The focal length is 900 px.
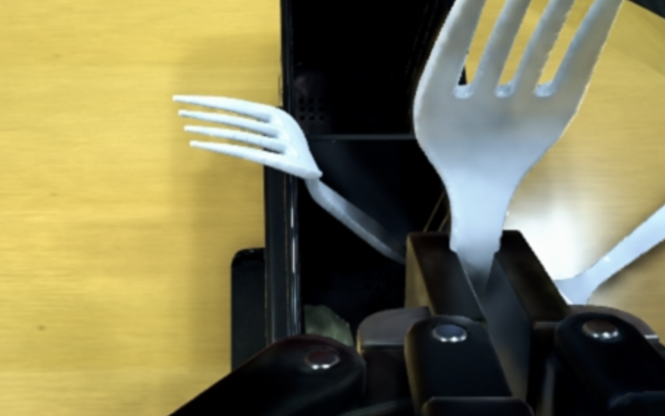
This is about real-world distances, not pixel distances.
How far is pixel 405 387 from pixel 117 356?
277mm

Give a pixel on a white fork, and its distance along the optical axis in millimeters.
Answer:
(478, 160), 150 millimeters

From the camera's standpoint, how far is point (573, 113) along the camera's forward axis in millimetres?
142

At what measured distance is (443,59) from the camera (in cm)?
12.8

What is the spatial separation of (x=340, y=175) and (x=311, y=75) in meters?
0.109

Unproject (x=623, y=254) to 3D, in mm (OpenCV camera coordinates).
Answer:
(125, 20, 396)

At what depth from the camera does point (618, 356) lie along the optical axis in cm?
11.9

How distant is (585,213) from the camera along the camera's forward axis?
415 millimetres

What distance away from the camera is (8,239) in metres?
0.396

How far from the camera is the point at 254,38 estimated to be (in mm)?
446

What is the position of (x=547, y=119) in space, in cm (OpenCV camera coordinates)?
(3.4, -1.4, 14.3)

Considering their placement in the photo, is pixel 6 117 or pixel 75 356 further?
pixel 6 117

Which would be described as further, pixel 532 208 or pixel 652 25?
pixel 652 25

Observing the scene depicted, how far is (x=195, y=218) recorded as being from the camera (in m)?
0.404

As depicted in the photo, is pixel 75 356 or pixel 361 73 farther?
pixel 361 73

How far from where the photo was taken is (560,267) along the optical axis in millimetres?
403

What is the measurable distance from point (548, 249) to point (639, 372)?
0.297m

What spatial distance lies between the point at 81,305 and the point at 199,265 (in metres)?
0.054
